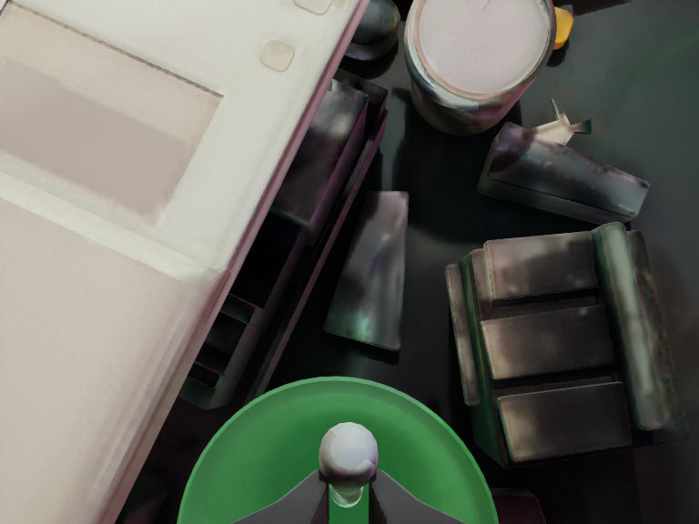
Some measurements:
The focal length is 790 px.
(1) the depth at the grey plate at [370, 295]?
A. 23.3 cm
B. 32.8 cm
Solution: B. 32.8 cm
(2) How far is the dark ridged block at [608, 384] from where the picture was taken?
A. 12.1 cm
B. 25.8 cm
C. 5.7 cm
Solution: B. 25.8 cm
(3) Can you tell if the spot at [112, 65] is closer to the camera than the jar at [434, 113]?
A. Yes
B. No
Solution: A. Yes
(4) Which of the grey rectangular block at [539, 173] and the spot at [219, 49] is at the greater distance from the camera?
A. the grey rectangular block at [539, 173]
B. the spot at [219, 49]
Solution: A. the grey rectangular block at [539, 173]
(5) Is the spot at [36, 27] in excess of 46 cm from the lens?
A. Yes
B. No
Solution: B. No
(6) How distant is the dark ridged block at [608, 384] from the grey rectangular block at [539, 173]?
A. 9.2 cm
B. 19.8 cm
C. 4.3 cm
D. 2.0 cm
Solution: A. 9.2 cm
